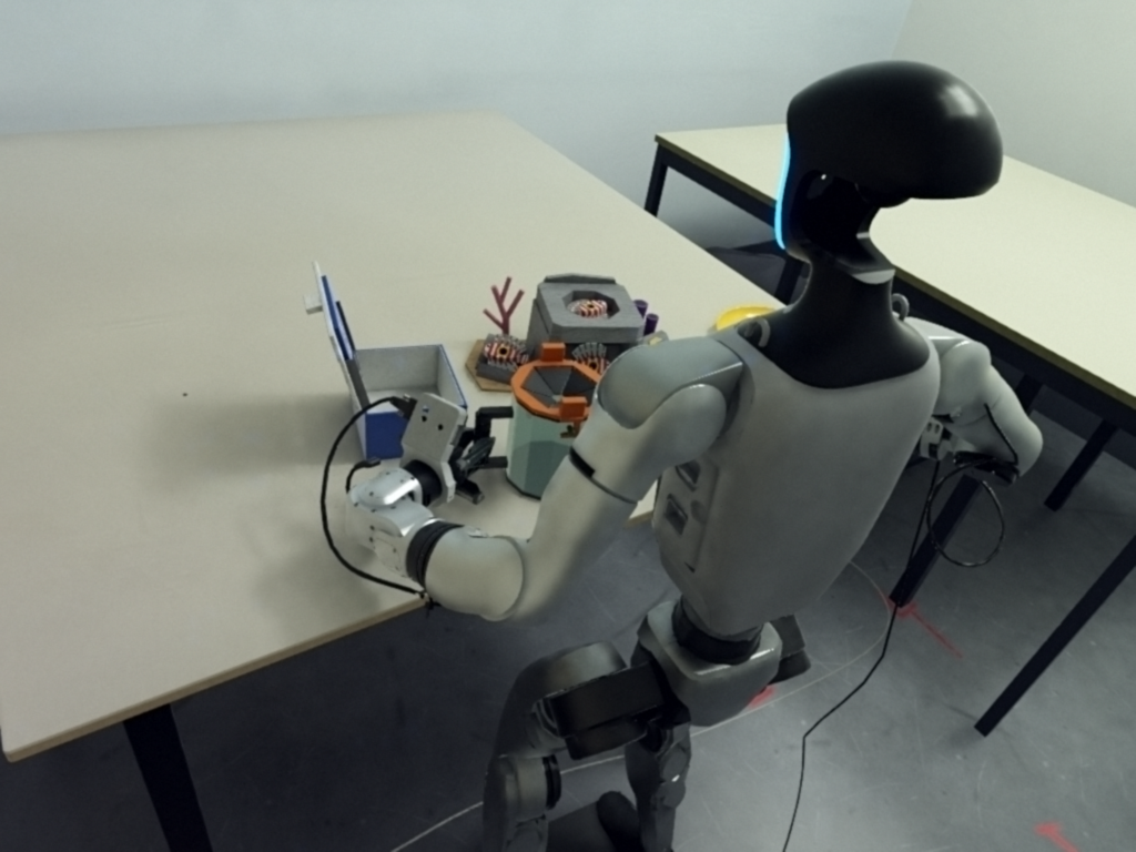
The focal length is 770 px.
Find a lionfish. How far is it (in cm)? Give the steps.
Location: (503, 343)
Edges: (485, 346), (527, 357)
Size in pixels = √((527 − 485)² + (357 − 346)²) = 43 px
Real size ≈ 6.0 cm
Distance from the camera = focal length × real size / size in pixels = 770 × 6.0 / 43 = 107.4 cm
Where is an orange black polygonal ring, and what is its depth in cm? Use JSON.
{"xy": [537, 395], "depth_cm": 84.1}
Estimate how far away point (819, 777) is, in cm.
153.6
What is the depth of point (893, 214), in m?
1.785
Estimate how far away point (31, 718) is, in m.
0.607
